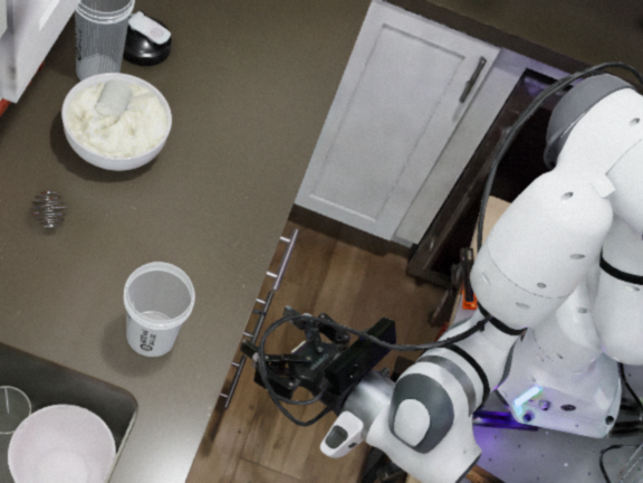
Does the surface at x=86, y=356 fall at a range of less than 3 m from the camera? -> yes
Say the depth of the white bowl at x=117, y=164. -> 1.51 m
Let me know the depth of the surface at x=418, y=186. -> 2.39 m
Tell me how far it is between the white bowl at x=117, y=164 and the surface at x=497, y=328. -> 0.62 m
Given the surface at x=303, y=443 and the surface at x=156, y=384, return the one closer to the camera. -> the surface at x=156, y=384
